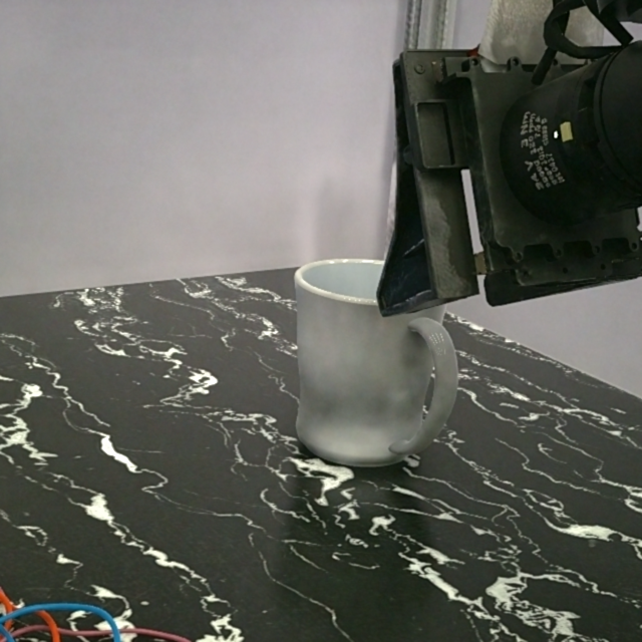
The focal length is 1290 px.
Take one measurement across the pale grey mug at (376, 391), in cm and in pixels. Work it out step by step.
Actual span: about 11.9 cm
Edge pixels: (375, 260), (378, 466)
Apparent span = sqrt((378 - 375)^2 + (466 - 260)^2) = 206 px
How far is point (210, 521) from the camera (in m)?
0.62
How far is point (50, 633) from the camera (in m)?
0.52
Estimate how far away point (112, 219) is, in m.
1.00
